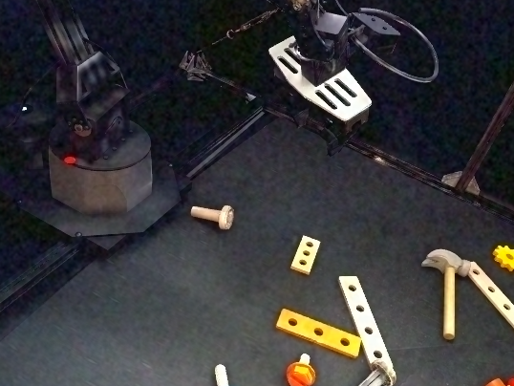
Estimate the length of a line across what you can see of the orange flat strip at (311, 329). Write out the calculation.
Actual size ≈ 10.9 cm
Opposite edges: (279, 317), (359, 348)
Size in pixels = √((359 − 279)² + (348 − 317)²) = 86 px
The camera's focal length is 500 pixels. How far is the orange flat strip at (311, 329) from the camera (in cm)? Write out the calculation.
Distance from the camera = focal length × actual size ÷ size in pixels = 500 × 10.9 ÷ 86 = 63.4 cm
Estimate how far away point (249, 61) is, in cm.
100.9
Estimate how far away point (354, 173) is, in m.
0.940
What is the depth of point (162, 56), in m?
0.952
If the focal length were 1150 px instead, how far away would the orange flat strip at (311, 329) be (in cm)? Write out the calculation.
Distance from the camera = focal length × actual size ÷ size in pixels = 1150 × 10.9 ÷ 86 = 145.8 cm
